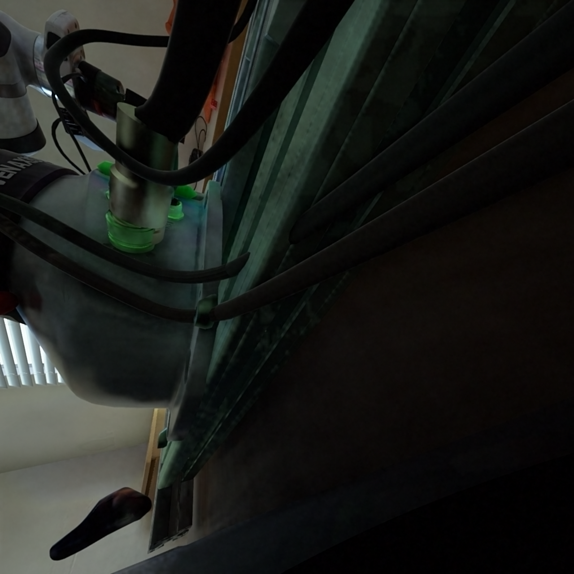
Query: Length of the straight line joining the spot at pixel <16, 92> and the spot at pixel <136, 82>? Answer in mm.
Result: 574 millimeters
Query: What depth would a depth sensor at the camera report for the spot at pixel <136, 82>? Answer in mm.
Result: 700 millimeters
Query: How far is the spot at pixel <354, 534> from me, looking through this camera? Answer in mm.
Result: 11 millimeters
